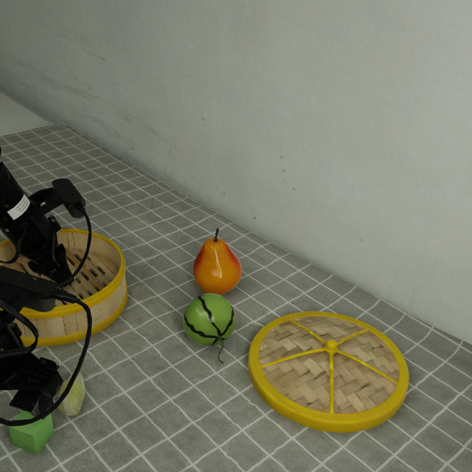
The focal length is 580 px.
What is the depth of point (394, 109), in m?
0.79
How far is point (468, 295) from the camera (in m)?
0.80
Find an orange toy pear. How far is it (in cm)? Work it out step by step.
Position in the image: (223, 265)
Opposite edges: (201, 247), (230, 290)
Apparent size = √((230 - 201)² + (290 - 247)²) = 52 px
Real size ≈ 8.2 cm
Depth = focal length × real size / apparent size = 580 × 8.2 / 52 = 91.5 cm
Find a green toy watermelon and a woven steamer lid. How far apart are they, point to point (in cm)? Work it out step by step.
Green toy watermelon: at (204, 324), depth ≈ 78.1 cm
Woven steamer lid: at (369, 374), depth ≈ 75.5 cm
Offset in the image plane ≈ 22.6 cm
Depth offset = 78.1 - 75.5 = 2.6 cm
Total distance = √(offset in the image plane² + depth offset²) = √(22.6² + 2.6²) = 22.7 cm
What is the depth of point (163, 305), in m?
0.90
